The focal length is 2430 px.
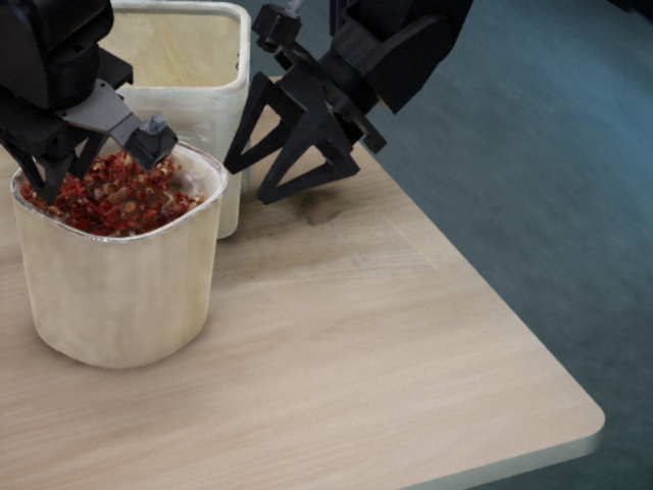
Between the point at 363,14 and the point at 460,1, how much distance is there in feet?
0.257

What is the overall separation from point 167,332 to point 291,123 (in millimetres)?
202

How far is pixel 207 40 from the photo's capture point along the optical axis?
2.065m

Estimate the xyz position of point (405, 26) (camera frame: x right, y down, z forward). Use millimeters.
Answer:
(61, -168, 1872)

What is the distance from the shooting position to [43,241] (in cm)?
182.0

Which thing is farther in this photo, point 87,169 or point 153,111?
point 153,111

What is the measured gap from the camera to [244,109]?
1.914 meters

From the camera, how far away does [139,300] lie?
1821 millimetres

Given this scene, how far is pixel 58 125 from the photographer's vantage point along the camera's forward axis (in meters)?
1.684

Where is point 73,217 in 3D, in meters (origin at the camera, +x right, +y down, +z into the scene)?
(-0.190, -0.020, 1.833)

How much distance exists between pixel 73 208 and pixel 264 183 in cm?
15.0

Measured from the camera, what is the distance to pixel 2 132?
1716 millimetres

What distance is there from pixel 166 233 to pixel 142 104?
0.558 feet

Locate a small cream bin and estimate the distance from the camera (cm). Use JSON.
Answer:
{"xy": [78, 297], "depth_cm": 182.8}

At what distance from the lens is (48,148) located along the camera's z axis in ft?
5.571

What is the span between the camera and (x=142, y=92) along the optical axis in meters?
1.925

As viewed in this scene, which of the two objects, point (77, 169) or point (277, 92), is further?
point (277, 92)
